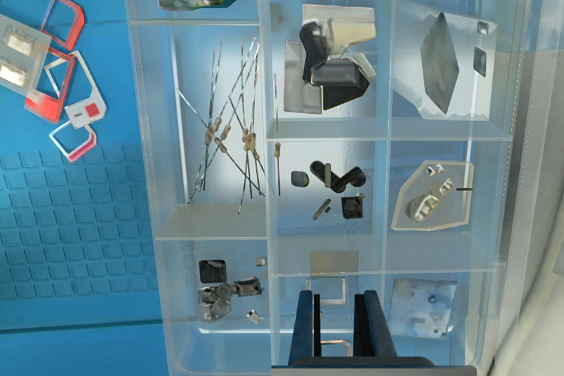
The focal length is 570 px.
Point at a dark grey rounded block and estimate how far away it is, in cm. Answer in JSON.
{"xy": [350, 83], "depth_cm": 19.1}
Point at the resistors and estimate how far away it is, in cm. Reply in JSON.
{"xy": [251, 136], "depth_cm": 18.6}
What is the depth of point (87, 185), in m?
0.224
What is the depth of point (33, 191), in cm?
22.4
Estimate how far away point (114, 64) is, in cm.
20.7
